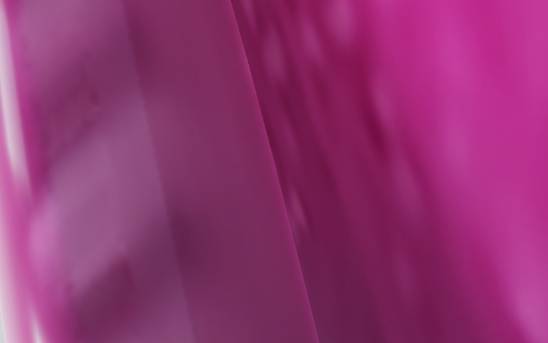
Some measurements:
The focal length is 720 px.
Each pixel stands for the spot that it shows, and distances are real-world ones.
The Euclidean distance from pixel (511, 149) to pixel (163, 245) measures 3.1 cm.
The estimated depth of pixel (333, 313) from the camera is 10.0 cm.
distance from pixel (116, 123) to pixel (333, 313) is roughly 4.7 cm
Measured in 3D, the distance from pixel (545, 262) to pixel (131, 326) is 3.5 cm.
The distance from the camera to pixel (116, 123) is 6.8 cm.
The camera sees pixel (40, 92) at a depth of 6.9 cm.
